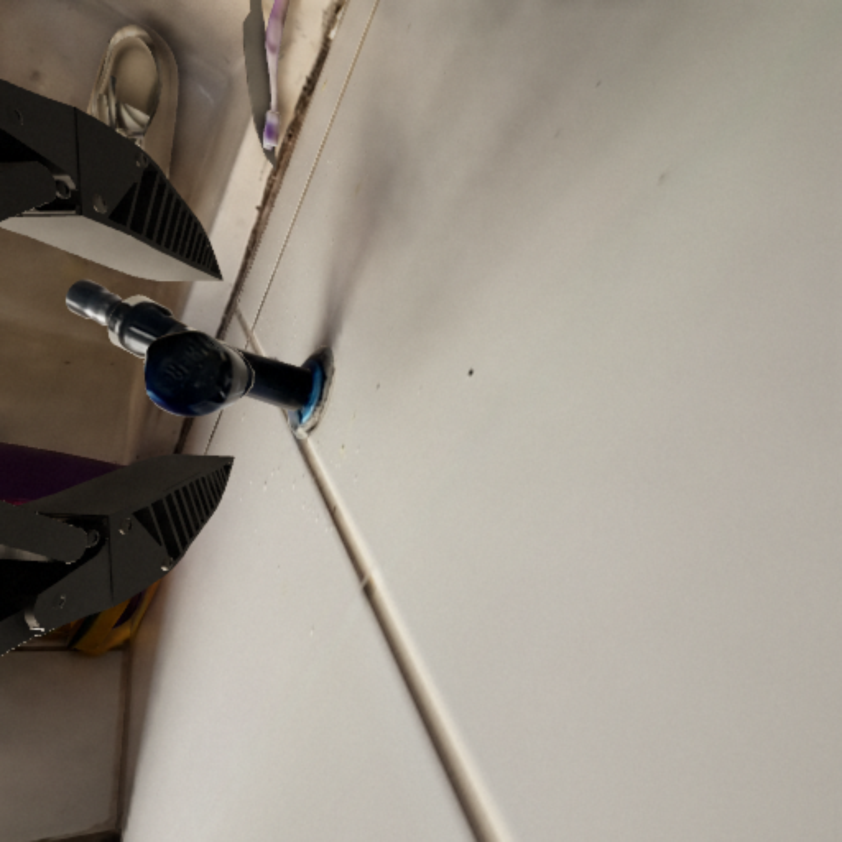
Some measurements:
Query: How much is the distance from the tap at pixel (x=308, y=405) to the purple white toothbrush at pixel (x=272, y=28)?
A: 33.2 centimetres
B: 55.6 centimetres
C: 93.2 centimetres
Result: A: 33.2 centimetres
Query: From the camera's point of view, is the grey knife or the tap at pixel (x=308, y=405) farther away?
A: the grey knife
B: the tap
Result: A: the grey knife
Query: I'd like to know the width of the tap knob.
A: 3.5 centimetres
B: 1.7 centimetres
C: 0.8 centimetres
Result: A: 3.5 centimetres
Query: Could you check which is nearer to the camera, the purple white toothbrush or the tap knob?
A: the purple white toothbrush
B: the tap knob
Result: B: the tap knob
